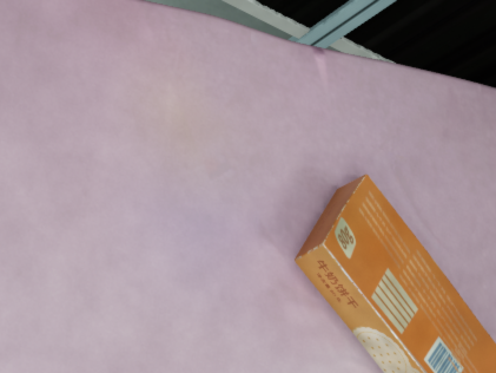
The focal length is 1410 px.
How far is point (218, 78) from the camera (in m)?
1.26
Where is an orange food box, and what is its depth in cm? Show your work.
Position in the image: (391, 295)
Edge pixels: (357, 338), (442, 271)
Span in pixels = √((442 - 357)² + (338 - 271)²) = 108 px
Physical span ≈ 9.8 cm
Depth = focal length · physical span / span in pixels = 1410 · 9.8 / 108 = 127.9 cm
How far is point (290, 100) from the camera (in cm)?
129.5
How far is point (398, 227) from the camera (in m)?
1.26
